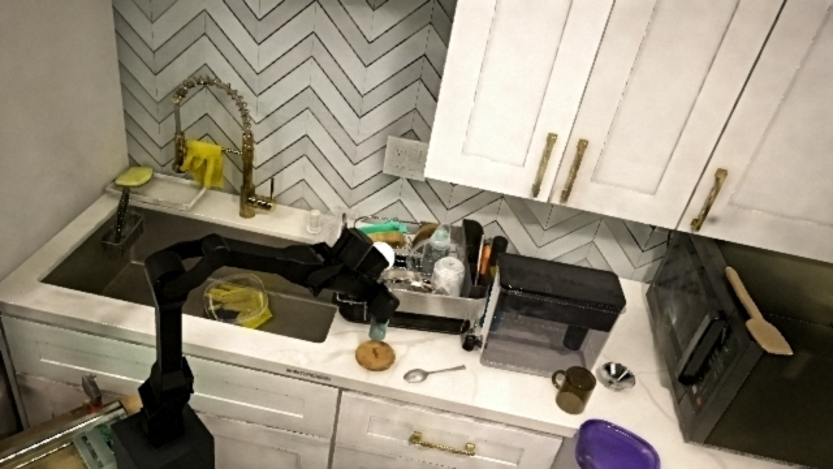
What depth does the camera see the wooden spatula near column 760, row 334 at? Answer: 1.19 metres
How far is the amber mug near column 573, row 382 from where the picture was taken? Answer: 1.36 metres
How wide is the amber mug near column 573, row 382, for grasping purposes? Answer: 0.08 metres
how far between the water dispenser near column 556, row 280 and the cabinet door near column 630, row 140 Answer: 0.35 metres
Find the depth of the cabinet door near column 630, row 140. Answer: 1.33 metres
